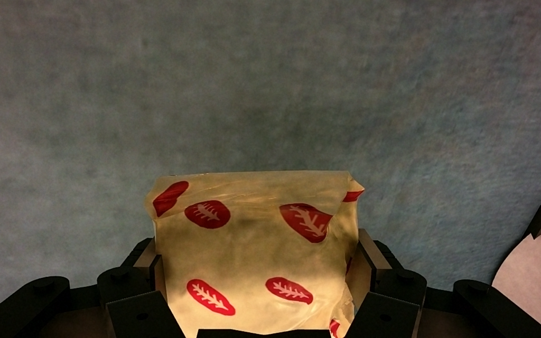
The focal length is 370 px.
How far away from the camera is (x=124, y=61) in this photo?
18.7cm

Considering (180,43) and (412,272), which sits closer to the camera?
(412,272)

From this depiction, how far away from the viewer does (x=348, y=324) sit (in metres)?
0.157

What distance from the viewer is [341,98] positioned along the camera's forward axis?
21.8 centimetres

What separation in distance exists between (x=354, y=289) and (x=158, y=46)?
14.5 cm

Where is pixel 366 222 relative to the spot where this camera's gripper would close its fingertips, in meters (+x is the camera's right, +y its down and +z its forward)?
(0.073, 0.006, 0.115)

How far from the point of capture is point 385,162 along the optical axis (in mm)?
246

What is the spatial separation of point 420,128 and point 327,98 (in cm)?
6.8

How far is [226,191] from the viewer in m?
0.123

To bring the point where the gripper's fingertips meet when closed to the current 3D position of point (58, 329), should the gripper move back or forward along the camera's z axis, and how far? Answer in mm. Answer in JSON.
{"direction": "back", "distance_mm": 56}

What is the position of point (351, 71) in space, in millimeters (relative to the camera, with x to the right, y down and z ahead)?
(45, -55, 211)

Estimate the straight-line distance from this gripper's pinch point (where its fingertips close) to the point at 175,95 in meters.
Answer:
0.098

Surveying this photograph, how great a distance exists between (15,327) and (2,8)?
15.0 centimetres

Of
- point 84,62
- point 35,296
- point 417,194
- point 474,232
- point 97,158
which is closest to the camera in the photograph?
point 35,296

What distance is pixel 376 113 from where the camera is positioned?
227 millimetres

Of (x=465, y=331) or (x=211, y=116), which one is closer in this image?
(x=465, y=331)

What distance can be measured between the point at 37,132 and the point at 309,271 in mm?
160

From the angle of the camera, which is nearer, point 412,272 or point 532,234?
point 412,272

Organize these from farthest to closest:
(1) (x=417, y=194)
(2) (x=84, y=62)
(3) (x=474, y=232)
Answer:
(3) (x=474, y=232) → (1) (x=417, y=194) → (2) (x=84, y=62)

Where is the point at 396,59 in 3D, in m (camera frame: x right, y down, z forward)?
(0.072, -0.062, 0.213)

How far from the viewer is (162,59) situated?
0.624 feet

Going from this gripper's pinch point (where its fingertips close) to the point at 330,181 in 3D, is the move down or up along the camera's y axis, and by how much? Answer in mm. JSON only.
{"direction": "up", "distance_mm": 29}

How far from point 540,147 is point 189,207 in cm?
26.2

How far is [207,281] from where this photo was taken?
0.434 ft

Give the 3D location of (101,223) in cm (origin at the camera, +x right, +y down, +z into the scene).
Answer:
(-10.4, 3.4, 23.0)

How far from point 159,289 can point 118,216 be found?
0.123 m

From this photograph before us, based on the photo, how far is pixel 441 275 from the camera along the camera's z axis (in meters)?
0.313
